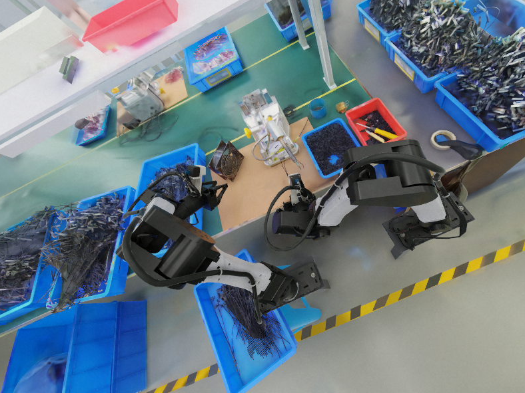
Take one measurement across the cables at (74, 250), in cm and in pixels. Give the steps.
Real size ≈ 27.2 cm
Edge pixels: (44, 243), (113, 260)
Size in the image = √((113 - 44)² + (260 - 243)²) = 71 px
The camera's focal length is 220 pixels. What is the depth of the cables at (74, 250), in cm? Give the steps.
Depth = focal length · real size / size in the image = 220 · 27.2 / 71 = 84.3 cm
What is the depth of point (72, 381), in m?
1.07
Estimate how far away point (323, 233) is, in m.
0.53
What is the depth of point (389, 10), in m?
0.92
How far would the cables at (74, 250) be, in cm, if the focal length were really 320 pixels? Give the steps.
Depth = focal length · real size / size in the image = 320 · 27.2 / 71 = 122.6 cm
